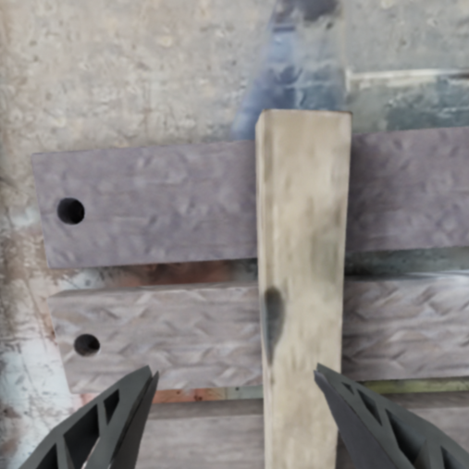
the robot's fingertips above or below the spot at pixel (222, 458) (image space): above
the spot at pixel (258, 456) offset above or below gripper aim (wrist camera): down 112 mm
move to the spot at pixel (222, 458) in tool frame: left 3 mm, then down 114 mm, then forward 35 mm
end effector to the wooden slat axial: 40 mm
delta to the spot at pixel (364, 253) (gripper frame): right 97 mm, then up 23 mm, then forward 88 mm
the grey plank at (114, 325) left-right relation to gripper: left
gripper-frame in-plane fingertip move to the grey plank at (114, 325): left 74 mm, then down 16 mm
